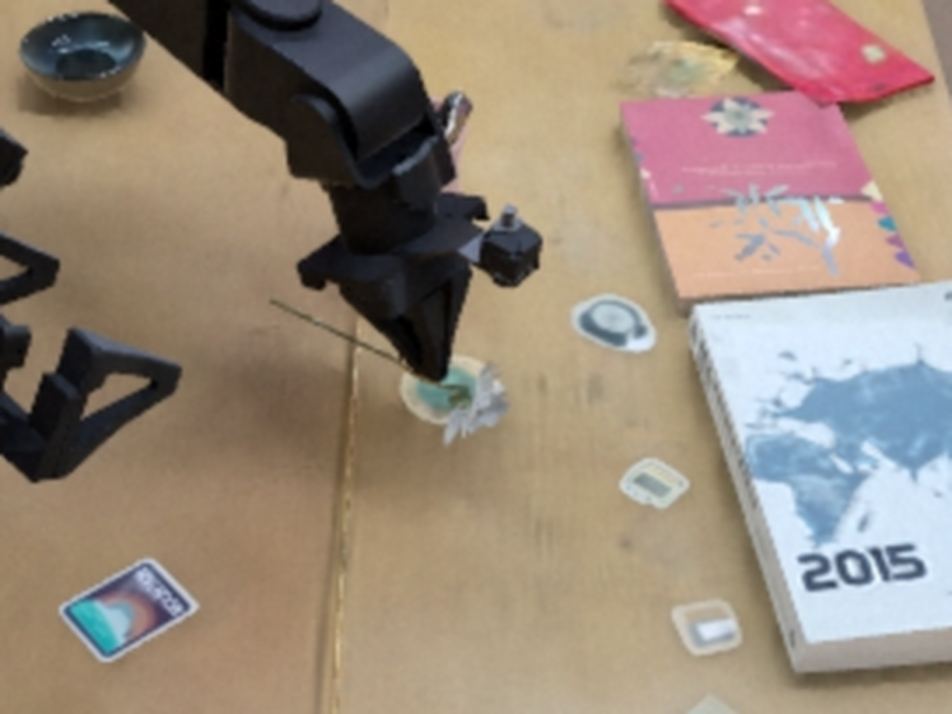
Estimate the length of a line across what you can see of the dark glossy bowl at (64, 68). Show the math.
Physical size ≈ 8.7 cm
Opposite edges: (21, 56), (142, 56)
Size in pixels = 142 - 21 = 121 px
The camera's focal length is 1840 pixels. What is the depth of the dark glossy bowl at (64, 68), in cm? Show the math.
Depth = focal length × physical size / size in pixels = 1840 × 8.7 / 121 = 132.3 cm
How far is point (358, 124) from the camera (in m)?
0.980
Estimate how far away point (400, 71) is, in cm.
100.2
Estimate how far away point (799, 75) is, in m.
1.418
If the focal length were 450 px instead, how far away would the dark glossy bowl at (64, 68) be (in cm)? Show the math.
Depth = focal length × physical size / size in pixels = 450 × 8.7 / 121 = 32.4 cm
